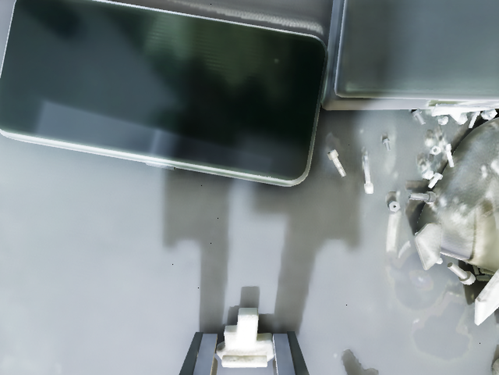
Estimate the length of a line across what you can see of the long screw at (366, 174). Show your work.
Physical span ~ 2.2 cm
Edges: (363, 155), (369, 193)
Span in the image = sqrt((369 - 363)**2 + (193 - 155)**2) = 38 px
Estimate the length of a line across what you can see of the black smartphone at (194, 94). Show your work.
Physical span ~ 16.3 cm
Edges: (2, 62), (318, 115)
Span in the image = sqrt((318 - 2)**2 + (115 - 62)**2) = 320 px
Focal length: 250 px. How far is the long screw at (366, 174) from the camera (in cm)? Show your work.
Distance = focal length * physical span / span in the image = 250 * 2.2 / 38 = 14.5 cm
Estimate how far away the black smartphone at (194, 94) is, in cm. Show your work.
Distance = focal length * physical span / span in the image = 250 * 16.3 / 320 = 12.7 cm
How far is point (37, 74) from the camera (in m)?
0.127
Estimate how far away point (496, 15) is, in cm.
11.7
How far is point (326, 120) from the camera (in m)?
0.144
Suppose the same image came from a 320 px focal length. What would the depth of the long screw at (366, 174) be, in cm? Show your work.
Distance = focal length * physical span / span in the image = 320 * 2.2 / 38 = 18.5 cm
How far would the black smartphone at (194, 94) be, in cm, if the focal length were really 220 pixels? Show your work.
Distance = focal length * physical span / span in the image = 220 * 16.3 / 320 = 11.2 cm
